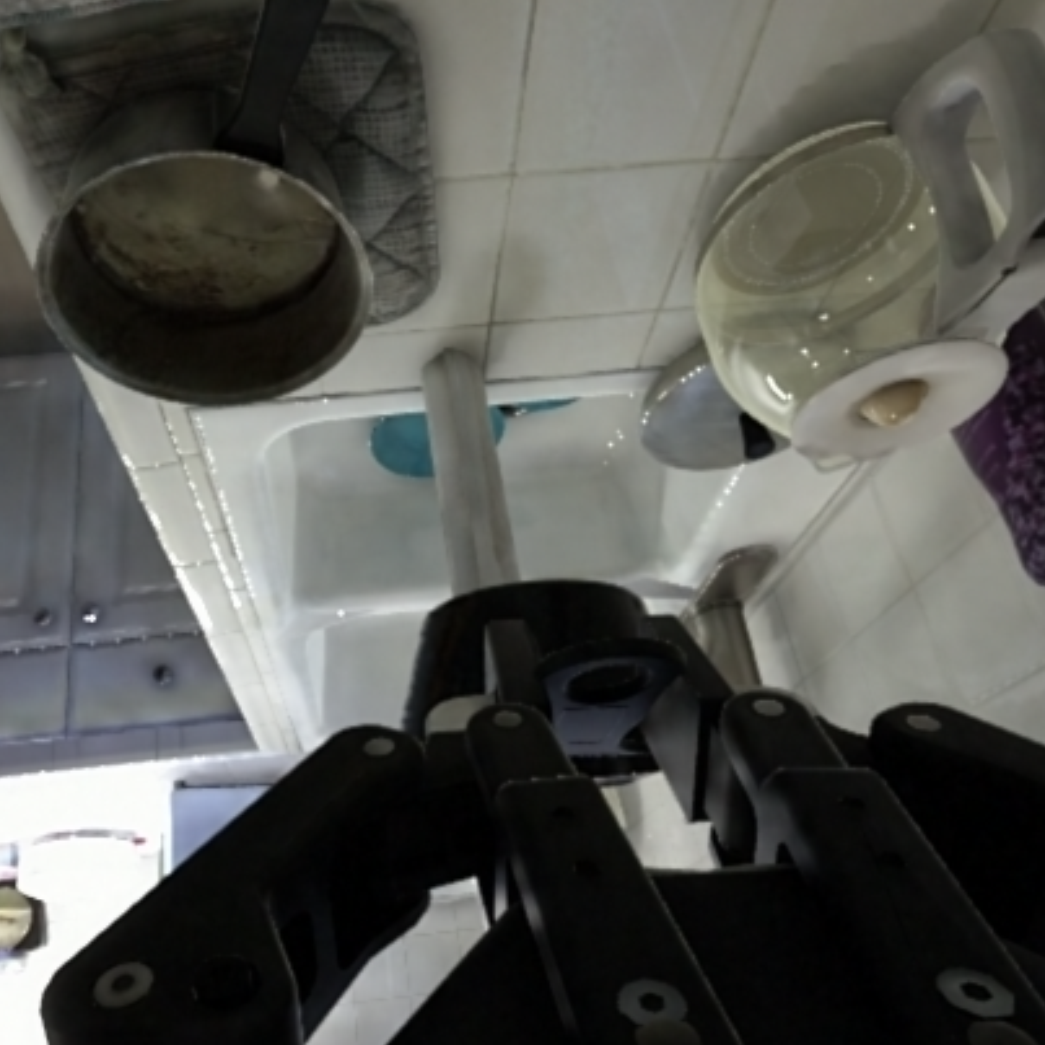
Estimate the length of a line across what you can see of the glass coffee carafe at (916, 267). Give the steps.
True size ≈ 15.7 cm
Edges: (833, 129), (993, 396)
Apparent size = √((993 - 833)² + (396 - 129)²) = 311 px
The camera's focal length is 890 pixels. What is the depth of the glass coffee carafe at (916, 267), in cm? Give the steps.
Depth = focal length · true size / apparent size = 890 · 15.7 / 311 = 44.9 cm
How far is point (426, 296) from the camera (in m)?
0.538
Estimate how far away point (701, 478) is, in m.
0.855
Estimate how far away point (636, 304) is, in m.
0.574
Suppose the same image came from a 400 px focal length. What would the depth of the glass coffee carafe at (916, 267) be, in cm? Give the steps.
Depth = focal length · true size / apparent size = 400 · 15.7 / 311 = 20.2 cm
